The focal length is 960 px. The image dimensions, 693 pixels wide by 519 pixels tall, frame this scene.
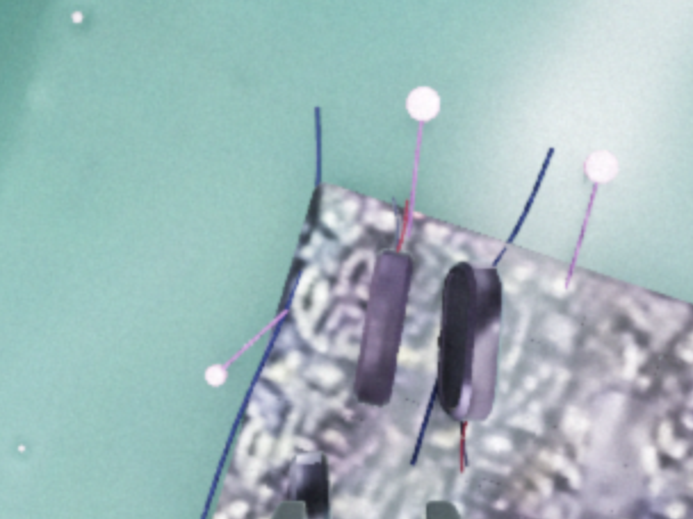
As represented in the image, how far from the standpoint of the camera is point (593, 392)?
133 mm

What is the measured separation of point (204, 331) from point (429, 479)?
0.040 metres

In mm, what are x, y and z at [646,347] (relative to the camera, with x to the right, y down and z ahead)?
(41, 12, 132)

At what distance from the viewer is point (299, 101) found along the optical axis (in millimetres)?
139

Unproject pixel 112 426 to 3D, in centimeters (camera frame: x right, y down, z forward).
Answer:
(-3.5, 2.5, 14.6)

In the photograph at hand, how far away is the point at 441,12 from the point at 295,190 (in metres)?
0.033

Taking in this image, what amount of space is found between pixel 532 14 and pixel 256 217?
0.049 m

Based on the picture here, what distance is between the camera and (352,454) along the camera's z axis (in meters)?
0.138

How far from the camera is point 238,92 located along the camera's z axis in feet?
0.460

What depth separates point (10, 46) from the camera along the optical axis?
14.5cm

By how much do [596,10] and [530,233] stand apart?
1.27 inches

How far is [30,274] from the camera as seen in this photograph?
0.481ft

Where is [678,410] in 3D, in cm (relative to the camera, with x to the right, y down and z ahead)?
(4.6, 2.1, 13.2)

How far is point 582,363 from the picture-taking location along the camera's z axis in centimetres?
13.3

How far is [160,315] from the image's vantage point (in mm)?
144

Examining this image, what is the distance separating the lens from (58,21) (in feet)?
0.471
